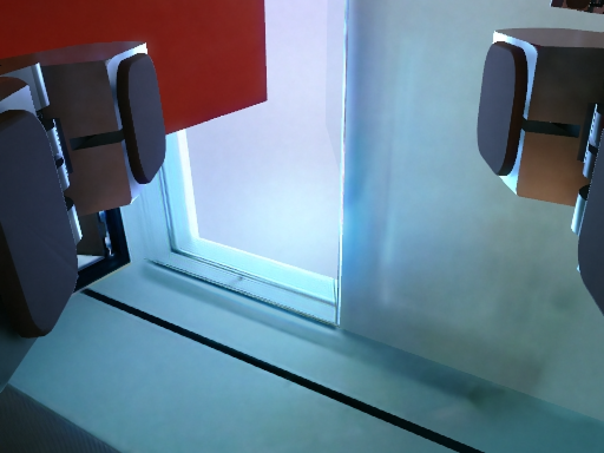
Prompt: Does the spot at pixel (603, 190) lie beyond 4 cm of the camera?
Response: Yes

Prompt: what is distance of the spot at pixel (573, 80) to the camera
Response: 10.1 cm

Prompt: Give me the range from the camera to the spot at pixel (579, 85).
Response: 10.1 cm

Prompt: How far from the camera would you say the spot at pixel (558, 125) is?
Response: 11.2 cm

